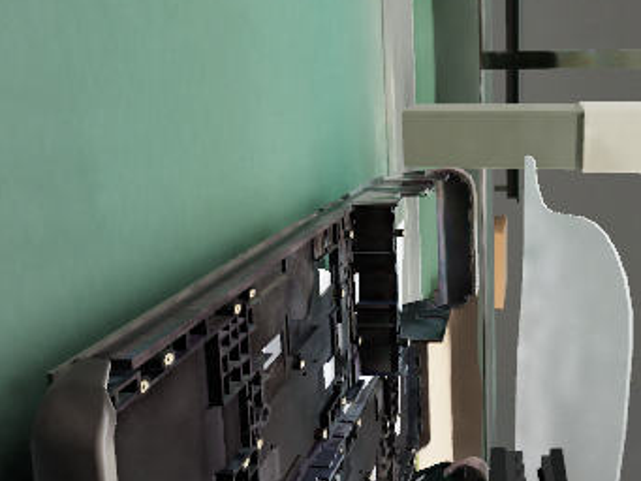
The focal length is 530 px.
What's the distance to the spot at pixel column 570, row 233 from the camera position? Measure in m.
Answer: 0.124
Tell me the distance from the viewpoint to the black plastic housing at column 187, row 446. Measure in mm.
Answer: 138
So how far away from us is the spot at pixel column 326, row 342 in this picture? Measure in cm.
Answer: 20.9
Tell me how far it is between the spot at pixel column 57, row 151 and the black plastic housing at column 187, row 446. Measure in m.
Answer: 0.068
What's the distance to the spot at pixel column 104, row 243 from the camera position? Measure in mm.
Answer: 133
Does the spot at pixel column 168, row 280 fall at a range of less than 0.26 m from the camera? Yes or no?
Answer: yes
